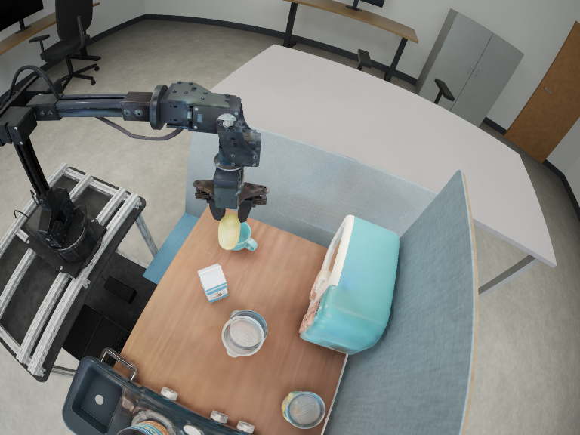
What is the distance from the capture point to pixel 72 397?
0.29 m

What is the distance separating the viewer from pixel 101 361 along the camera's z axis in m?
0.35

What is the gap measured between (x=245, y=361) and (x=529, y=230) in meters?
1.05

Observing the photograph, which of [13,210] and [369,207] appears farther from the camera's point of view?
[13,210]

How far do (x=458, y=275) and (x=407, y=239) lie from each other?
201 mm

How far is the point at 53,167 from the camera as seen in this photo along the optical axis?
1357 millimetres

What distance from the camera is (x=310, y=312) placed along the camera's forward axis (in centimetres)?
43.3

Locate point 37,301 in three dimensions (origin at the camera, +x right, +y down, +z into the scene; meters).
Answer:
(-0.576, 0.192, 0.416)

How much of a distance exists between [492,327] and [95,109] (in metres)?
1.94

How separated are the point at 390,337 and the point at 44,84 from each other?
1.935ft

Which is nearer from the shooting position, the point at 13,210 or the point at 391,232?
the point at 391,232

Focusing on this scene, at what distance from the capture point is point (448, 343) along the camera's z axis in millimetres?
225

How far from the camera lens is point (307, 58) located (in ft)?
3.75

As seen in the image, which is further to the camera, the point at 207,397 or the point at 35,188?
the point at 207,397

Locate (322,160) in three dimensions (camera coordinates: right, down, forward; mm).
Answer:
(78, -136, 641)

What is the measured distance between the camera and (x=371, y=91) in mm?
1051

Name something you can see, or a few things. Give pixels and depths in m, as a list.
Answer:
- pale yellow corn (229, 235): 0.388 m

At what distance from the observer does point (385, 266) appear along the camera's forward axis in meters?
0.42
